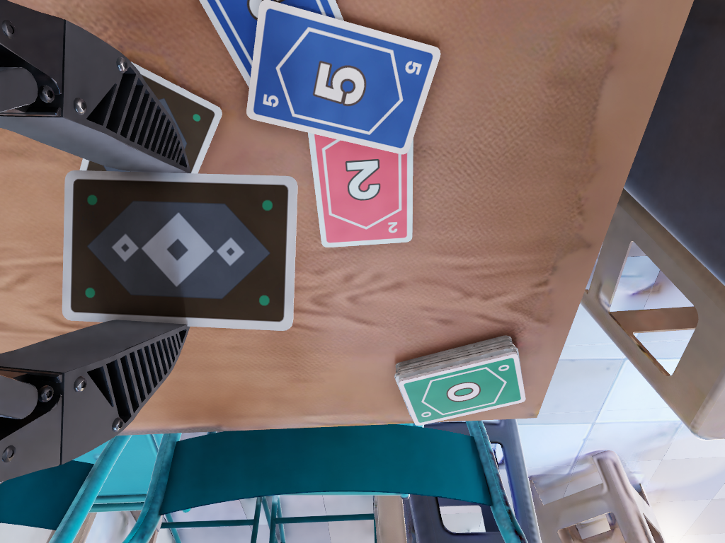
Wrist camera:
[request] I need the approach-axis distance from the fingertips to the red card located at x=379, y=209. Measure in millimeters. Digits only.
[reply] 107
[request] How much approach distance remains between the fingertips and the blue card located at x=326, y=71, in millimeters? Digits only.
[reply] 59
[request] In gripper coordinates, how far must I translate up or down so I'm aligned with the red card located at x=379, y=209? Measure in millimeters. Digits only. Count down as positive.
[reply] -22
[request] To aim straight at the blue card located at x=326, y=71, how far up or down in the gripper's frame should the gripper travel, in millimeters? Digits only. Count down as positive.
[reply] -83
